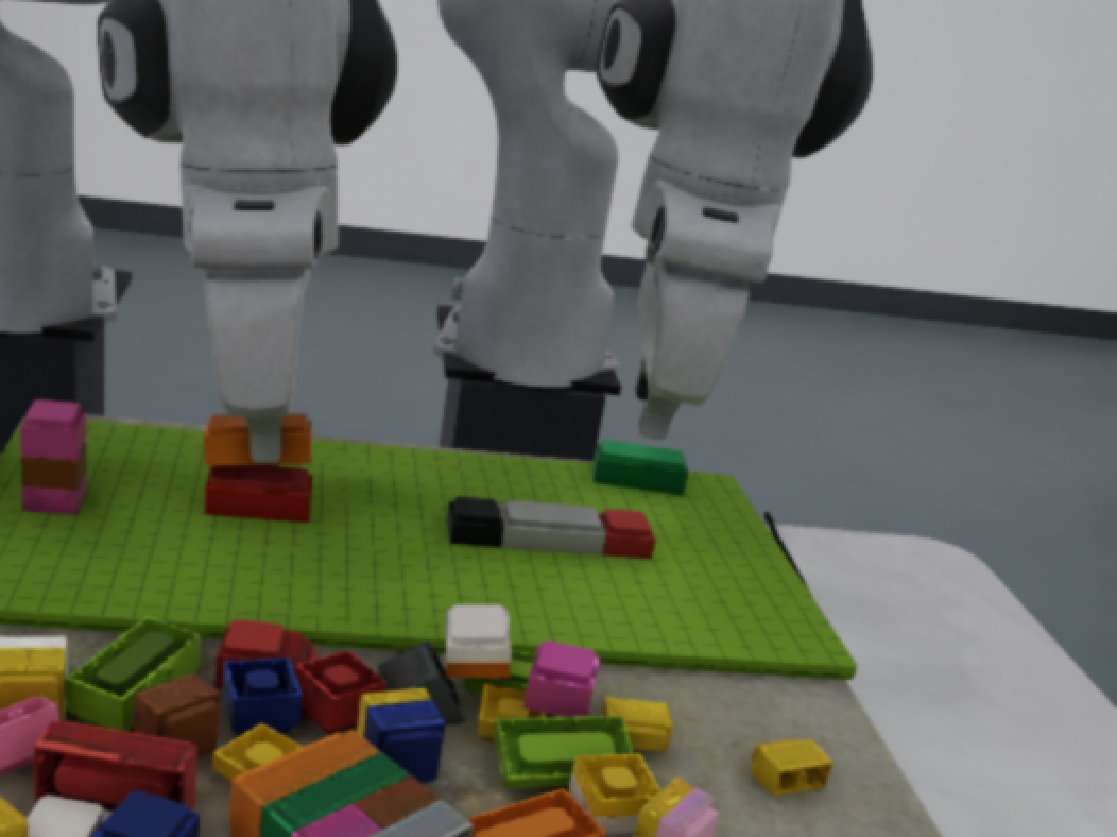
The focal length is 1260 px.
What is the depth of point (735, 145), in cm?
73.5
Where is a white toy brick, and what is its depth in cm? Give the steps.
Position in the image: (485, 655)
Opposite edges: (478, 605), (478, 677)
Apparent size = 677 - 605 = 72 px
Actual size ~ 3.6 cm
Depth = focal length * actual size / apparent size = 1260 * 3.6 / 72 = 63.0 cm
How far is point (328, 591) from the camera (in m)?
0.70
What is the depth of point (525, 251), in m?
1.16
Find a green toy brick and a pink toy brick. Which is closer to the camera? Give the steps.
Green toy brick: pixel (650, 472), depth ~ 87.4 cm
Pink toy brick: pixel (551, 670), depth ~ 60.6 cm
Compare the depths: 60.6 < 87.4
Answer: pink toy brick
